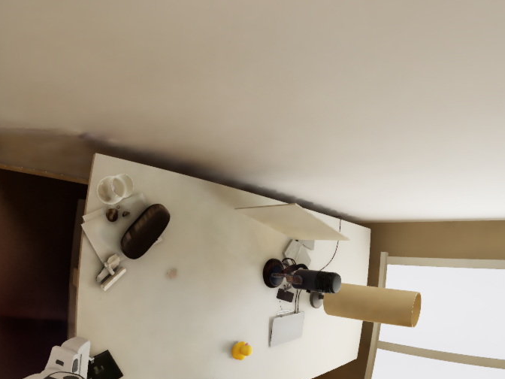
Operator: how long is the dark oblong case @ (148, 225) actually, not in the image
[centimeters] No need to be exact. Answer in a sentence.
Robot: Measured end to end, the dark oblong case @ (148, 225) is approximately 17 cm.
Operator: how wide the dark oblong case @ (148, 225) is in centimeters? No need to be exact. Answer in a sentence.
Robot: The true width of the dark oblong case @ (148, 225) is 8 cm.
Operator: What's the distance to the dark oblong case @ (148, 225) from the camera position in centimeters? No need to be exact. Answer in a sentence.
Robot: Seen from the camera, the dark oblong case @ (148, 225) lies at a depth of 79 cm.
